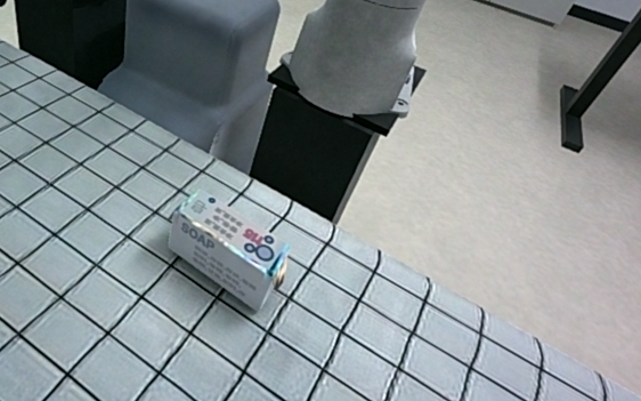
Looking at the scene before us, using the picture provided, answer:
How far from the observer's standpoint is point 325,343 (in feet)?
1.280

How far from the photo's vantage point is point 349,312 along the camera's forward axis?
0.418 meters

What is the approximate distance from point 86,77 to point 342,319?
2.145ft

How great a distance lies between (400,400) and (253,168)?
0.418m

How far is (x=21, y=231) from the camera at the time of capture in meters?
0.360

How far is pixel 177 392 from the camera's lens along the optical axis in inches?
12.78

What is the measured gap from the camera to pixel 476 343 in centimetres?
44.0

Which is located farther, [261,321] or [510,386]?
[510,386]

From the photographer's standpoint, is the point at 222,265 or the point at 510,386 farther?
the point at 510,386

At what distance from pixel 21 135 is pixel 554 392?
1.671 feet

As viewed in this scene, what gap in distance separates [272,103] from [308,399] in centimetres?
39.4

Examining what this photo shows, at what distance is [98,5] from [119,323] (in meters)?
0.609

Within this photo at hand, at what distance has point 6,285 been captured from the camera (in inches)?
12.89

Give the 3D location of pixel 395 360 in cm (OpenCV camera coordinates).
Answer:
(5.1, 11.8, 40.2)

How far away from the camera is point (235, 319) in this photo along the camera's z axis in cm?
37.7

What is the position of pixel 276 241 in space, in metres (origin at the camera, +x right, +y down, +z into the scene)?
(-0.036, 0.031, 0.376)

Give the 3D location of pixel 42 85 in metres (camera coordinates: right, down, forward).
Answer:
(-0.316, -0.129, 0.490)

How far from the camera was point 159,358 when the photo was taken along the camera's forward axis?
0.335 metres

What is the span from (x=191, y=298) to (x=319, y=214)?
0.365 metres

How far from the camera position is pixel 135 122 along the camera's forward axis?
1.624ft
